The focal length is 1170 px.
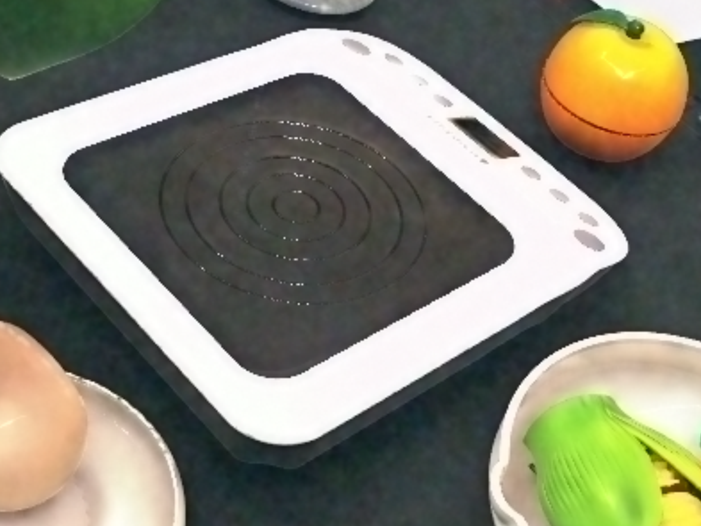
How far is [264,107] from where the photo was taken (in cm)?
42.2

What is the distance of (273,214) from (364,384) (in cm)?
7.3

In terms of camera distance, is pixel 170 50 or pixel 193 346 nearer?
pixel 193 346

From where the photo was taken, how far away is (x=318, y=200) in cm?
39.2

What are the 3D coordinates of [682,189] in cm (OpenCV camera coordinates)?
(14.0, -3.1, 48.9)

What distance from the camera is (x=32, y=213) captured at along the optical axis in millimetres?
374

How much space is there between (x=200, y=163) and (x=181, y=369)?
3.49 inches

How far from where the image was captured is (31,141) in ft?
1.274

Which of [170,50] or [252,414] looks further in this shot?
[170,50]

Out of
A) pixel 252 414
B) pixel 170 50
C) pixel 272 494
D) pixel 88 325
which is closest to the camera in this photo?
pixel 252 414

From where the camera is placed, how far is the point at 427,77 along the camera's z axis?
0.470 m

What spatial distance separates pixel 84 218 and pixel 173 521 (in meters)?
0.102

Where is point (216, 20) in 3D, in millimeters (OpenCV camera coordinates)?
(-57, -104, 514)

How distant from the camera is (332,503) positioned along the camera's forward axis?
34.9 centimetres

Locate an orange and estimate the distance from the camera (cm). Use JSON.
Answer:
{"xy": [651, 75], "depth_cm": 45.4}

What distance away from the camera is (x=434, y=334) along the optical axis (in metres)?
0.358

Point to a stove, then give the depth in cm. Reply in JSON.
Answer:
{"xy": [255, 254], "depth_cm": 36.9}

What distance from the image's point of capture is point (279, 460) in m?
0.335

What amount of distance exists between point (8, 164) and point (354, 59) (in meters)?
0.141
